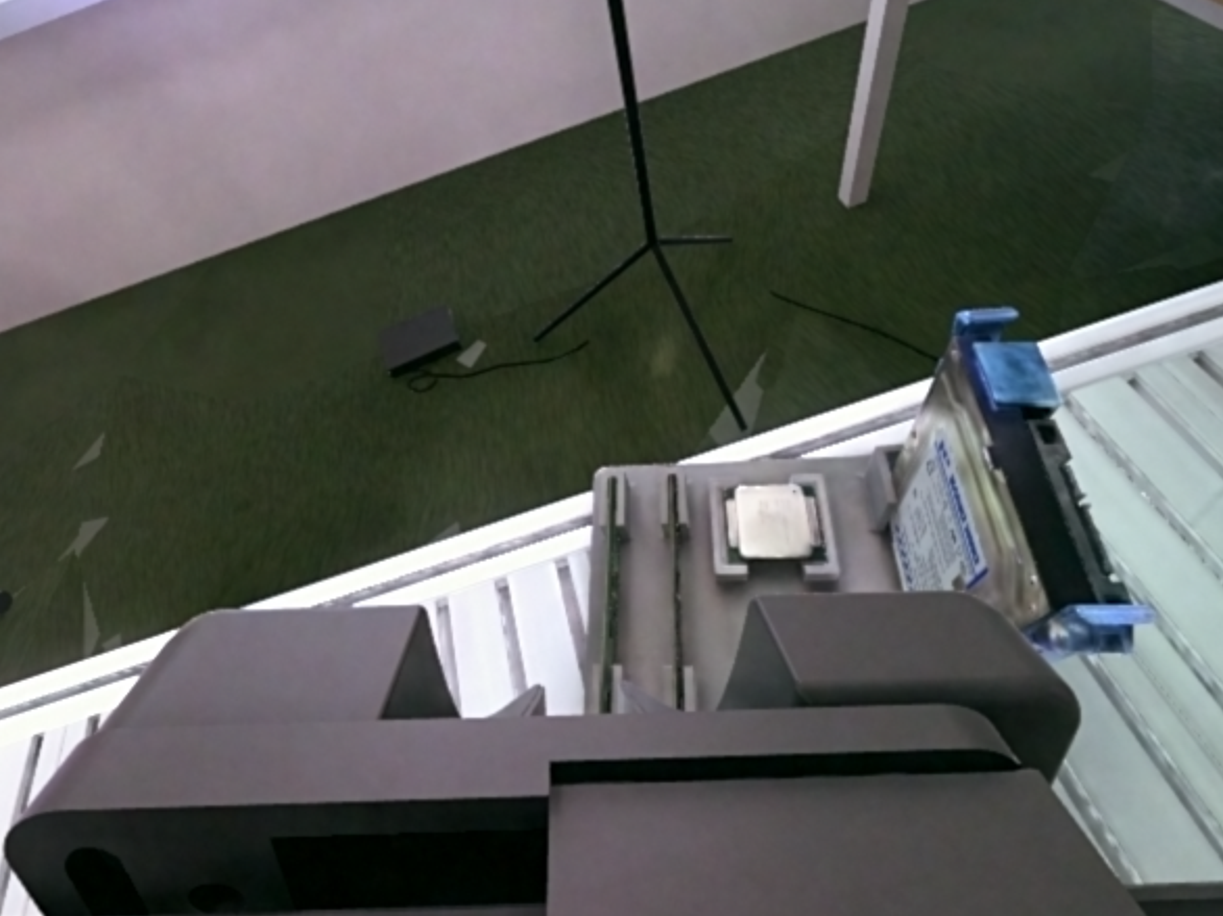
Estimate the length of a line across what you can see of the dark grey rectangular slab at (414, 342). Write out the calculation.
Physical size ≈ 21.6 cm
Opposite edges: (382, 356), (456, 325)
Size in the image = sqrt((456 - 382)^2 + (356 - 325)^2) = 80 px
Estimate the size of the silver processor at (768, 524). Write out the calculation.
Physical size ≈ 5.2 cm
Opposite edges: (724, 526), (820, 522)
Size in the image = sqrt((820 - 724)^2 + (526 - 522)^2) = 96 px
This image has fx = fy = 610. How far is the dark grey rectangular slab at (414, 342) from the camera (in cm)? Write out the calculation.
Depth = focal length * physical size / size in the image = 610 * 21.6 / 80 = 164.7 cm
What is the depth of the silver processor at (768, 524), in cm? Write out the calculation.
Depth = focal length * physical size / size in the image = 610 * 5.2 / 96 = 33.0 cm
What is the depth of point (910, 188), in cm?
159.1
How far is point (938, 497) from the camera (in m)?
0.26
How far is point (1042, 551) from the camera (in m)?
0.18
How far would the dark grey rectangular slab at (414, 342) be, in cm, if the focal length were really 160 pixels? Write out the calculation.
Depth = focal length * physical size / size in the image = 160 * 21.6 / 80 = 43.2 cm
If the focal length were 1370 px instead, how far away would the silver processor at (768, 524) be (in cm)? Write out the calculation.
Depth = focal length * physical size / size in the image = 1370 * 5.2 / 96 = 74.2 cm
